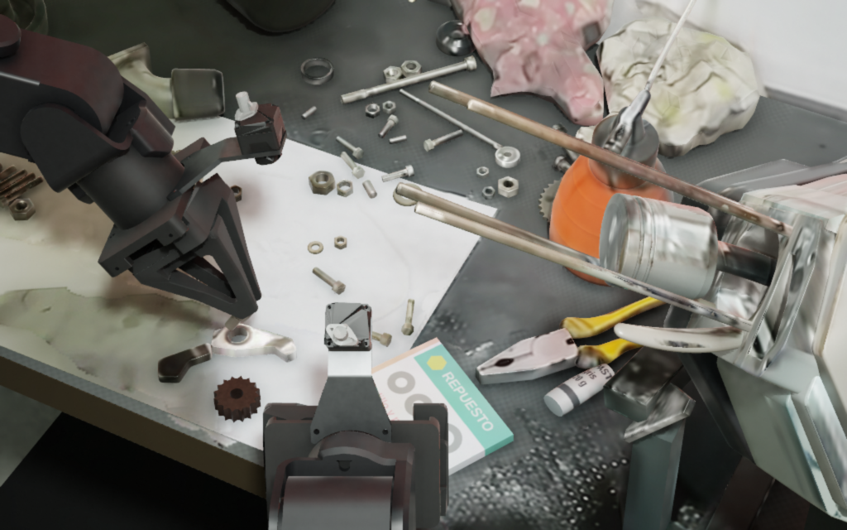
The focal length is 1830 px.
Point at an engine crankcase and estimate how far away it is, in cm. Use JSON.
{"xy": [781, 371], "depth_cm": 86.7}
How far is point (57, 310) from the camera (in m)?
1.320
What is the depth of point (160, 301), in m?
1.324
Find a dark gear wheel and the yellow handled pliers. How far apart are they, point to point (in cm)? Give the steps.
Dark gear wheel: pixel (241, 397), depth ~ 125.9 cm
Yellow handled pliers: pixel (519, 363), depth ~ 126.2 cm
Gap across the image ~ 19.4 cm
Depth gap = 126.2 - 125.9 = 0.3 cm
Distance = sqrt(gap across the image**2 + depth gap**2) = sqrt(19.4**2 + 0.3**2) = 19.4 cm
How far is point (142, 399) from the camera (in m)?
1.263
